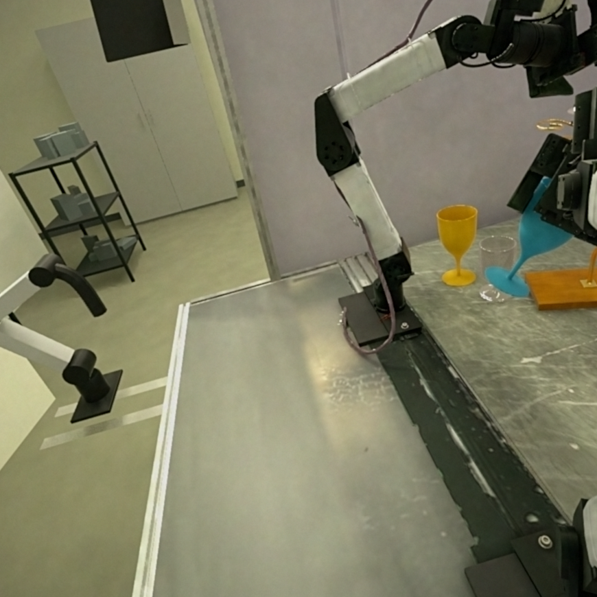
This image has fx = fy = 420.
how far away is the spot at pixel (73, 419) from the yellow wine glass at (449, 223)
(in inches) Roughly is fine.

34 inches

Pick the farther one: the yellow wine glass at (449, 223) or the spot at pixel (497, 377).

The yellow wine glass at (449, 223)

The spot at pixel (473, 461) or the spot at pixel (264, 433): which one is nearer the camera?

The spot at pixel (473, 461)

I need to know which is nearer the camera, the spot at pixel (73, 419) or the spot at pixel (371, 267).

The spot at pixel (73, 419)

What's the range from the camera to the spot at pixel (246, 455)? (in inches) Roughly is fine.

27 inches

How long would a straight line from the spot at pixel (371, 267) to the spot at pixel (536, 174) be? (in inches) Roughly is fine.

23 inches

